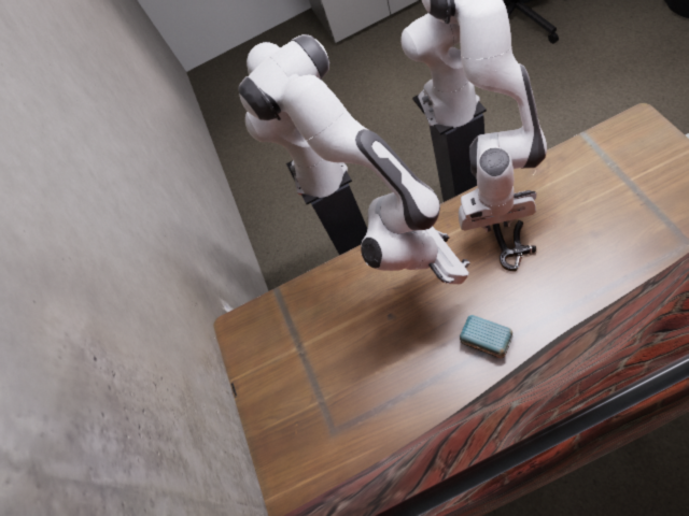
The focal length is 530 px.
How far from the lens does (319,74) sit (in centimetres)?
117.8

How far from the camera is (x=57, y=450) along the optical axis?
745 mm

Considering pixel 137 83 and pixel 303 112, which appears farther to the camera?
pixel 137 83

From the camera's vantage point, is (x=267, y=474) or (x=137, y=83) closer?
(x=267, y=474)

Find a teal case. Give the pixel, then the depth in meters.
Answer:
(484, 338), 1.338 meters

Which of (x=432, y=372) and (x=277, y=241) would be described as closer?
(x=432, y=372)

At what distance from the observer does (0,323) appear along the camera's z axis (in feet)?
2.507

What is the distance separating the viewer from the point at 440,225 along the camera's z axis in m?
1.589

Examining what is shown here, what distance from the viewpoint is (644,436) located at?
6.380 feet

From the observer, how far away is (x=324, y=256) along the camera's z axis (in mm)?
2701

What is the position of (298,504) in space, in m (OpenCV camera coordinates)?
(-0.112, 0.607, 1.307)

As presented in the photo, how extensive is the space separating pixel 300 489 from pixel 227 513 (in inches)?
9.68

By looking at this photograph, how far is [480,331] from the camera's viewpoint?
1.348m

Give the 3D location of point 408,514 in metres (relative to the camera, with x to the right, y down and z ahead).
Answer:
(0.060, 0.240, 0.496)

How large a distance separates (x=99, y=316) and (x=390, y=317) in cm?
75.8

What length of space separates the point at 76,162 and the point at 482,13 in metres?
0.988

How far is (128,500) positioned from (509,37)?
1153 mm

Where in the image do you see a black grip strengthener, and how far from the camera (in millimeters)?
[498,235], 1494 millimeters

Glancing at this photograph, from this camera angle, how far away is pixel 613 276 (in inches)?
54.22
